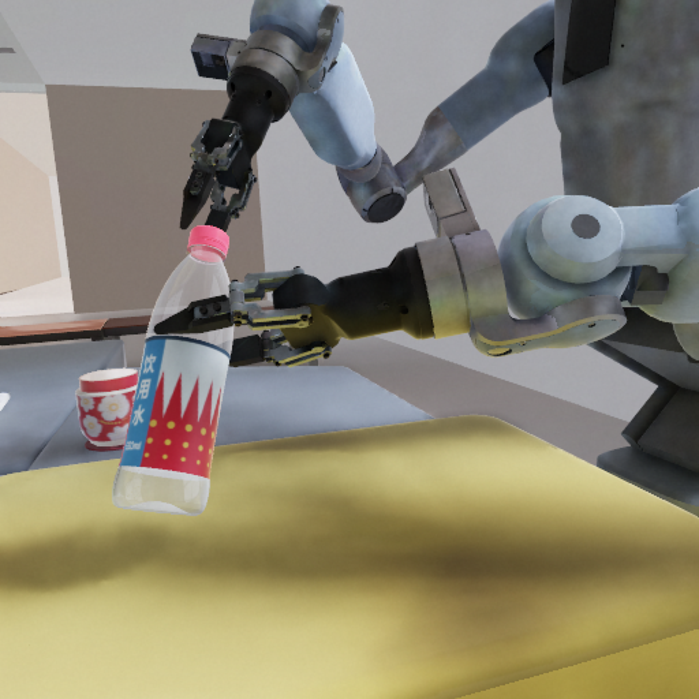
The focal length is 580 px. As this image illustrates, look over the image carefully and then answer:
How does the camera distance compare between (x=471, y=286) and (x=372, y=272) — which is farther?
(x=372, y=272)

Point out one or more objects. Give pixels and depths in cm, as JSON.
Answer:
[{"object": "clear water bottle", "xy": [146, 475], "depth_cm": 39.1}]

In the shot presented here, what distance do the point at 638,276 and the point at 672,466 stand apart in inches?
21.58

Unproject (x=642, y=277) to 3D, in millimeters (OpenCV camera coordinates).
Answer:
(205, -50, 409)

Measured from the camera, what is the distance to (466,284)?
0.40 metres

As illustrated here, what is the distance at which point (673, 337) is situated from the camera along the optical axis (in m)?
0.72

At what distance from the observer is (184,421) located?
0.41 metres

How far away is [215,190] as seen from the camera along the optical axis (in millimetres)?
641

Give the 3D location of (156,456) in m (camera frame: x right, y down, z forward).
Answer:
(-0.131, 0.073, 0.396)

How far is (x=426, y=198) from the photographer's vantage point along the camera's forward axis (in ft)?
1.51

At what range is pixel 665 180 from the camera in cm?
64.6

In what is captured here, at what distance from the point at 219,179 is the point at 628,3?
48.3 cm

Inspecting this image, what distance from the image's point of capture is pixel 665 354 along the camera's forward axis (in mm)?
742

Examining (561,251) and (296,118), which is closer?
(561,251)

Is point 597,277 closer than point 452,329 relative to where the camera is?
Yes

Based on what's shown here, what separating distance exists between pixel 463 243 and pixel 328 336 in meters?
0.13

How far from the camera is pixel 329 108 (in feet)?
2.44

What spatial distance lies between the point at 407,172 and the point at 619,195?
0.39m
